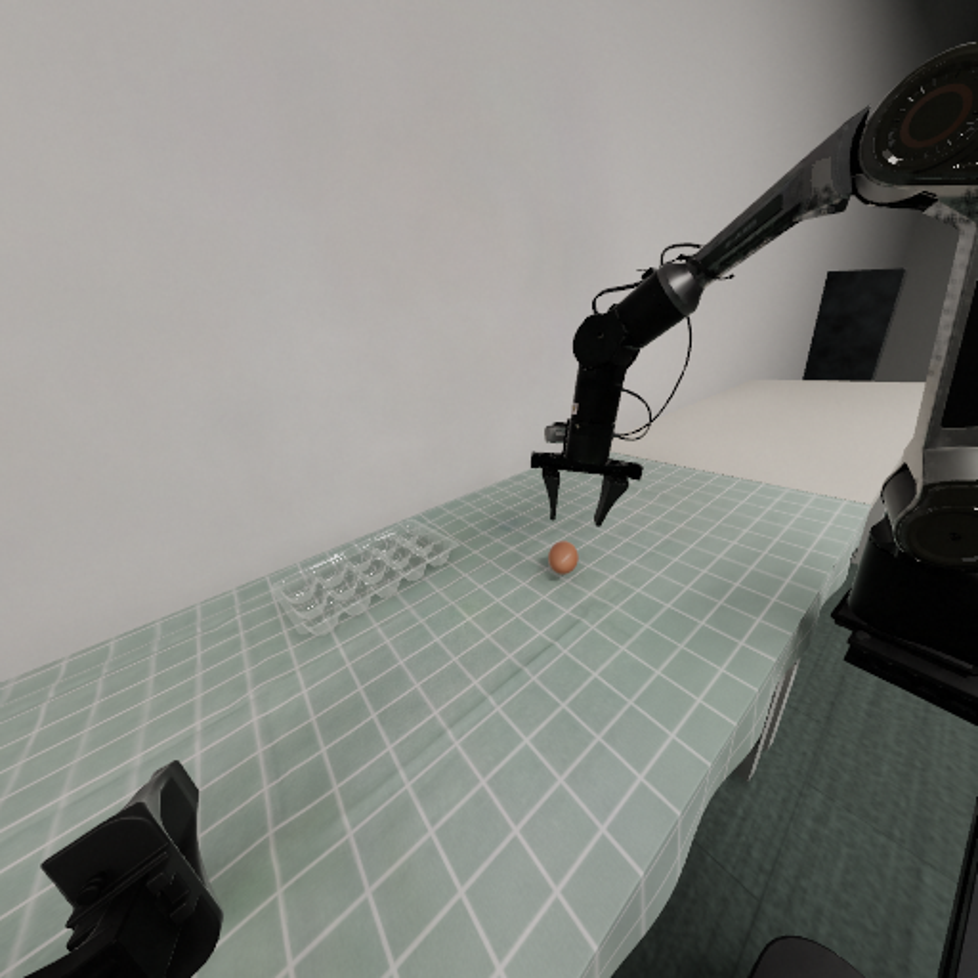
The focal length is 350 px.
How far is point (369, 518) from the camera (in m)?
0.68
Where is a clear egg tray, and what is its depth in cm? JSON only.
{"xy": [373, 568], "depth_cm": 56.1}
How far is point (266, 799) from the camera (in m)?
0.29
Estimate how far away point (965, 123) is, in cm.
21.0
